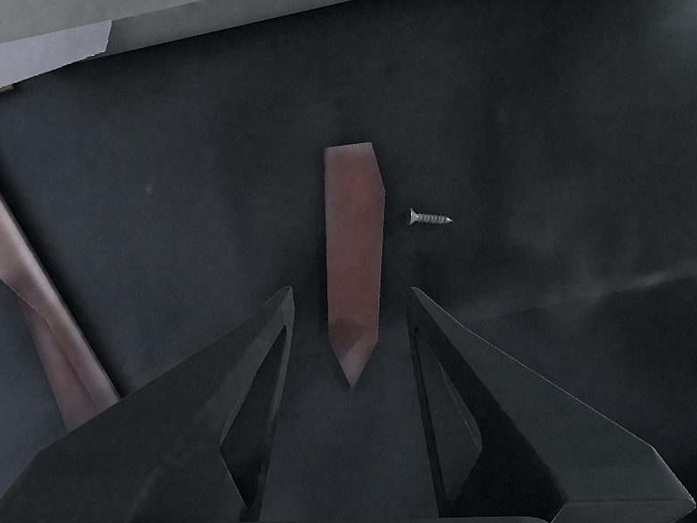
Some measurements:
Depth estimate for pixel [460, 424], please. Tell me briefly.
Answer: The estimated depth of pixel [460, 424] from the camera is 90 mm.
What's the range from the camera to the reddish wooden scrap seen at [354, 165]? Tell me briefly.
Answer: The reddish wooden scrap seen at [354, 165] is at a depth of 115 mm.
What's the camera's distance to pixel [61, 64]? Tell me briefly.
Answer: The camera sees pixel [61, 64] at a depth of 95 mm.
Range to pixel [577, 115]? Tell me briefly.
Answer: The distance between the lens and pixel [577, 115] is 111 mm.
